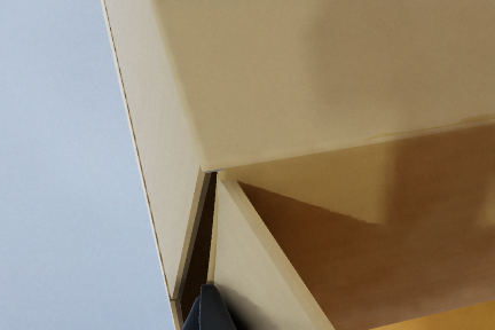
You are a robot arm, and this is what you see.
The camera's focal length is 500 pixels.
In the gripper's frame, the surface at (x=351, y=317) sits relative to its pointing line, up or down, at 3.3 centimeters down.
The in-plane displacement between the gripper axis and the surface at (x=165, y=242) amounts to 1.0 centimeters to the left and 1.0 centimeters up.
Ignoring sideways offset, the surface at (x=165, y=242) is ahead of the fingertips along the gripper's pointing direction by 1.2 centimeters.
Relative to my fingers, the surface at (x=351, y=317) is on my right.
